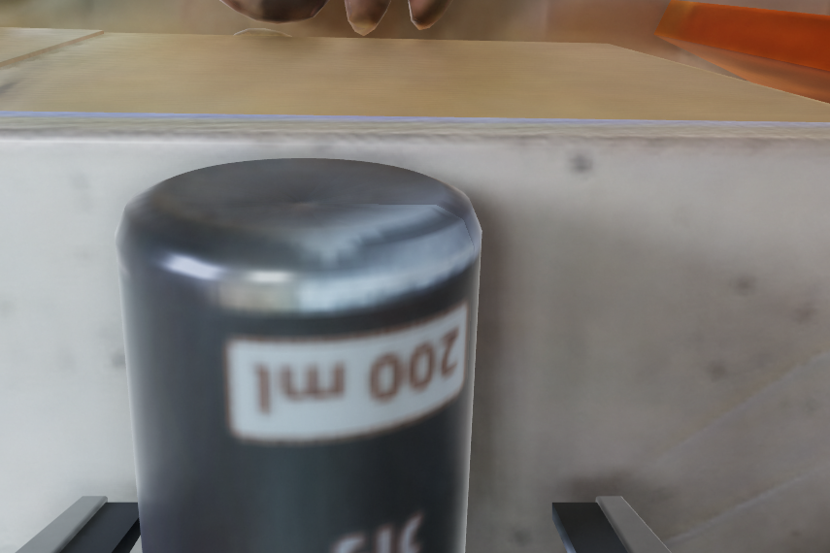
jaw tips to the surface at (627, 105) forward along the tool axis - 30.4 cm
closer to gripper tips (the surface at (492, 79), the surface at (160, 104)) - the surface at (160, 104)
horizontal and vertical fingertip correction for the surface at (627, 105) - right: 12.6 cm and up: 10.2 cm
